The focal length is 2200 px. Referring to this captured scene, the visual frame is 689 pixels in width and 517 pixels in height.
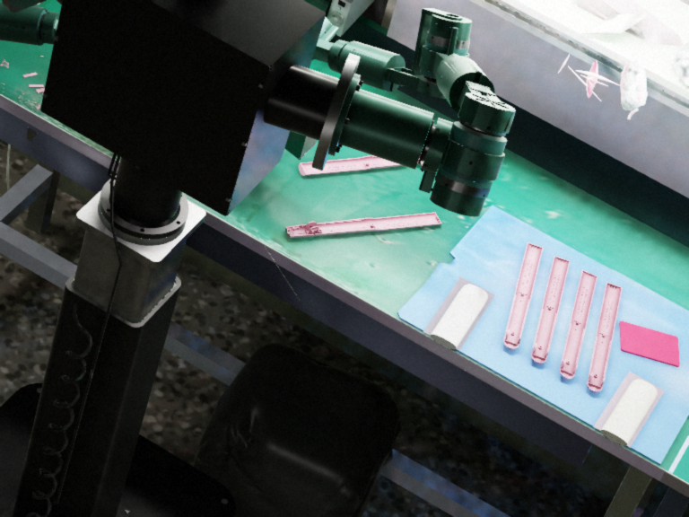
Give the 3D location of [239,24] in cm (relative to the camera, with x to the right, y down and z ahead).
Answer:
(-14.2, -31.7, 298.1)

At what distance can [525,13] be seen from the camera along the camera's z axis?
367.0 cm

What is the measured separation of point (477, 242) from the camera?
12.456 ft

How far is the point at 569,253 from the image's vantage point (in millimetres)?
3836

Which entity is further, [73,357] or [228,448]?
[228,448]

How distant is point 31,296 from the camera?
185.64 inches

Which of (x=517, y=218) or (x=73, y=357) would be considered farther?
(x=517, y=218)

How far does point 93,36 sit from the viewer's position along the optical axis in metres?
3.054

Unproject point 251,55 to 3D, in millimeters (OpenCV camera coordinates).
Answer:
(-124, -272, 2941)

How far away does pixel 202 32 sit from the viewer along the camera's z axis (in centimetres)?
295.7

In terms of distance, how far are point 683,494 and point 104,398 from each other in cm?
93.8

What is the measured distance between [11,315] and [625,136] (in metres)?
1.419

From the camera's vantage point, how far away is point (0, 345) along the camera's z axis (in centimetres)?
459.5

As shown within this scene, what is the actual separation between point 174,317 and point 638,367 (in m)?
1.399

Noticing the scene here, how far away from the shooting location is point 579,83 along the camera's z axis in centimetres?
401.1

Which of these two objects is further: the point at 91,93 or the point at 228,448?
the point at 228,448

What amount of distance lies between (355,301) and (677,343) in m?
0.560

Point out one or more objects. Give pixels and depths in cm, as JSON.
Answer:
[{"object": "white elongated block", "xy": [633, 391], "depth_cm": 360.9}, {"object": "pink rail", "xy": [527, 275], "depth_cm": 376.5}]
